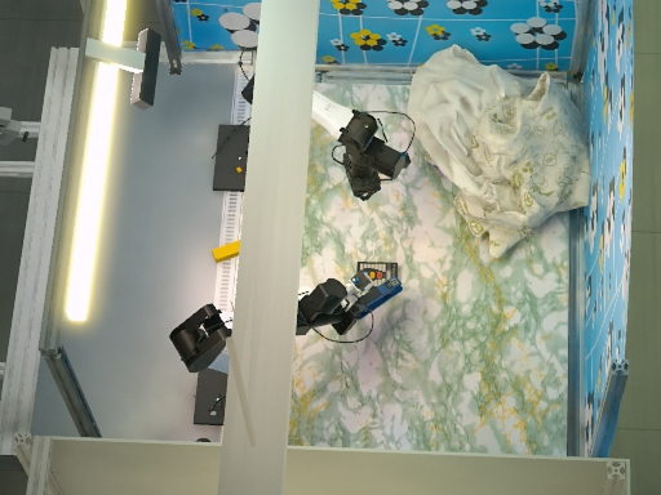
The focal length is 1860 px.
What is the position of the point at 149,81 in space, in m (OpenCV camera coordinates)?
(-0.354, -0.323, 3.632)

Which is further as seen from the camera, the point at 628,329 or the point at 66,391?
the point at 628,329

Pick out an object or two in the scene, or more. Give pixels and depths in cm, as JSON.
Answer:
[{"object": "white cloth", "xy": [451, 112], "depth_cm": 449.6}, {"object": "yellow box", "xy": [220, 252], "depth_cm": 444.8}, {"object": "patterned cloth", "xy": [549, 164], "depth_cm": 443.3}]

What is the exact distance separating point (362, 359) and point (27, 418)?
0.786 metres

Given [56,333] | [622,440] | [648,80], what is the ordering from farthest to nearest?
[648,80], [622,440], [56,333]

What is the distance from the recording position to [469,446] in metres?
4.226

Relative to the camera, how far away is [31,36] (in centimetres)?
568.3

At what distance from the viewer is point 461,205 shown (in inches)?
175.07

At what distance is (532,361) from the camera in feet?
14.146

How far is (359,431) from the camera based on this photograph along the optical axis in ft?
13.957

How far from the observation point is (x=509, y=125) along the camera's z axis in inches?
174.37

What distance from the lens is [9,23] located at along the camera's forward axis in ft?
18.726

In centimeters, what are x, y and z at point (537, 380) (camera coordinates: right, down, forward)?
(47.7, 30.8, 429.0)

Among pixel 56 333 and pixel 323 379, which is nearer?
pixel 56 333

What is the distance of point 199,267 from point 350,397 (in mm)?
495

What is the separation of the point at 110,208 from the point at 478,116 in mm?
921

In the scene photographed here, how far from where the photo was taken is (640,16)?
18.433ft

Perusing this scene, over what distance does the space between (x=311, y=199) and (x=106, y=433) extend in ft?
2.500
